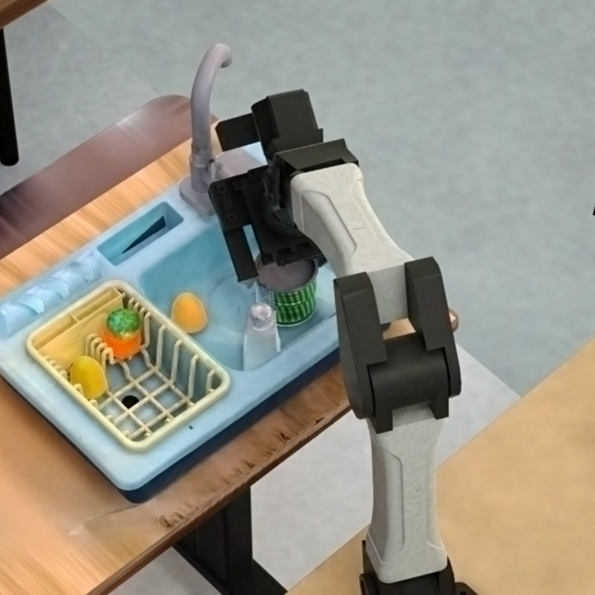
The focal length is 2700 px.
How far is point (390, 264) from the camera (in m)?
2.310
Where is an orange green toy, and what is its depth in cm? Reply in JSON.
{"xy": [128, 337], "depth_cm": 266.8}
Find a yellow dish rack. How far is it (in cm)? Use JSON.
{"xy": [69, 331], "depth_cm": 267.0}
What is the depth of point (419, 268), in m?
2.296
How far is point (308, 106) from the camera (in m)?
2.541
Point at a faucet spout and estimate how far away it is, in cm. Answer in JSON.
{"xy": [217, 51], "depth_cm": 270.4}
